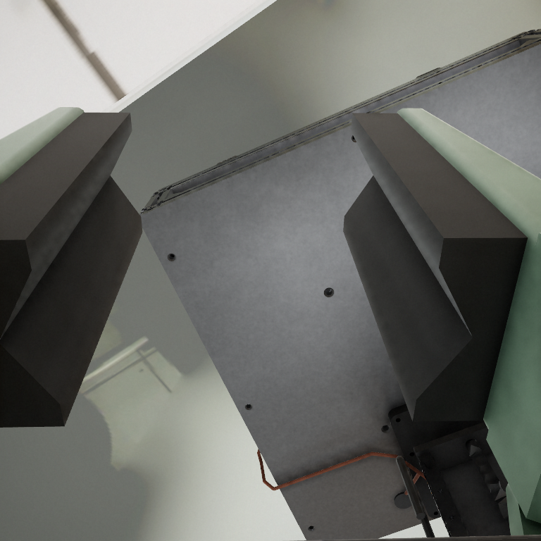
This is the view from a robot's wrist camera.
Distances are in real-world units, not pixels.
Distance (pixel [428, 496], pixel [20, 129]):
32.7 in
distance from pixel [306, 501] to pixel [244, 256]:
14.9 in
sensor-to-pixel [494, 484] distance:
25.1 in
